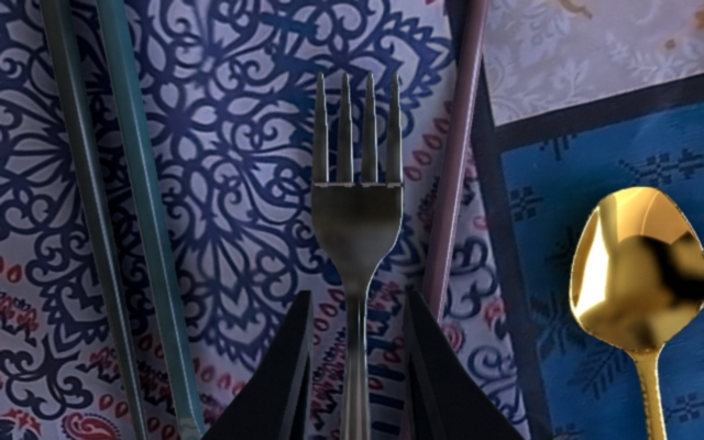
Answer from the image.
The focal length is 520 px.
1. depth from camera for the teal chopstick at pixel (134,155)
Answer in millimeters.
133
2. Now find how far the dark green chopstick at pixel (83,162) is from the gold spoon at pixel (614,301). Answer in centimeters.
15.2
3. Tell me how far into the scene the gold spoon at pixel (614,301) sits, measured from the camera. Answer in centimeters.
15.1
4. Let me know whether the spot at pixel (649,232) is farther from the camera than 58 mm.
yes
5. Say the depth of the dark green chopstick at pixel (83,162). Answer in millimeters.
134
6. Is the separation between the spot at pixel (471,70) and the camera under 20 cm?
yes
